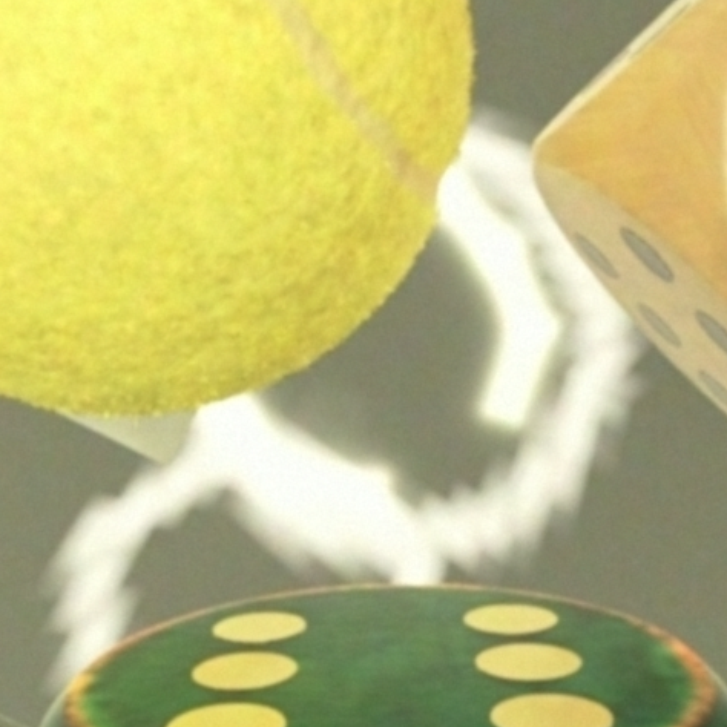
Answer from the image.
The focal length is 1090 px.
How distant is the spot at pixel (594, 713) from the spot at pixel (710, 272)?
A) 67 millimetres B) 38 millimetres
B
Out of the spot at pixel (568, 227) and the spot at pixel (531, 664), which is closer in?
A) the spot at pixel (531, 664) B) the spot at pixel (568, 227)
A
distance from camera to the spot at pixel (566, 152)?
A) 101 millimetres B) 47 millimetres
A
